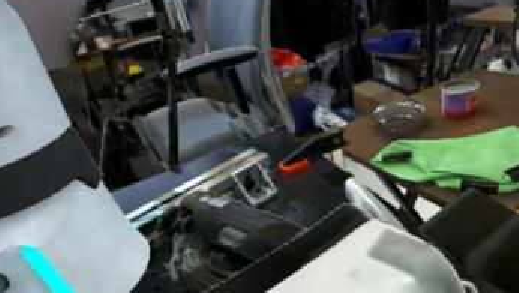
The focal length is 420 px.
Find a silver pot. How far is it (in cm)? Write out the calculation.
Position in the image: (404, 116)
Edge pixels: (375, 122), (422, 114)
Apparent span = √((422 - 375)² + (122 - 114)²) = 48 px
Physical span ≈ 9.2 cm
Depth = focal length × physical span / apparent span = 420 × 9.2 / 48 = 80.5 cm
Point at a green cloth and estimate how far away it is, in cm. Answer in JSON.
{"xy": [482, 161], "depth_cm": 63.7}
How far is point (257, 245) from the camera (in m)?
0.402
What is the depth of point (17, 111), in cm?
28.4
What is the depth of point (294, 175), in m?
0.589
